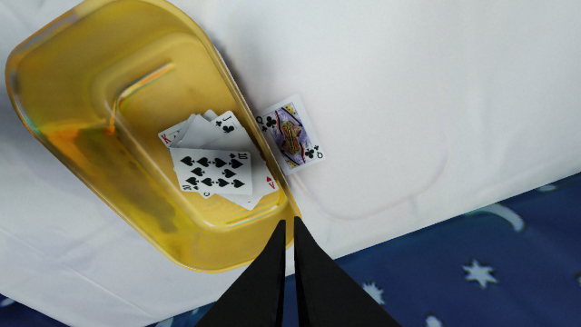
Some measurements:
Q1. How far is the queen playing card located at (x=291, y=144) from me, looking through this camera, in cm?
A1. Around 22.6 cm.

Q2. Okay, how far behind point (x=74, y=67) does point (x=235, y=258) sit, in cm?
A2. Around 7.8 cm.

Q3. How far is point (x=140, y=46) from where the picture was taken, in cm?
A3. Around 16.7 cm.

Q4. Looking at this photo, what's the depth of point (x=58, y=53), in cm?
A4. Around 13.7 cm.

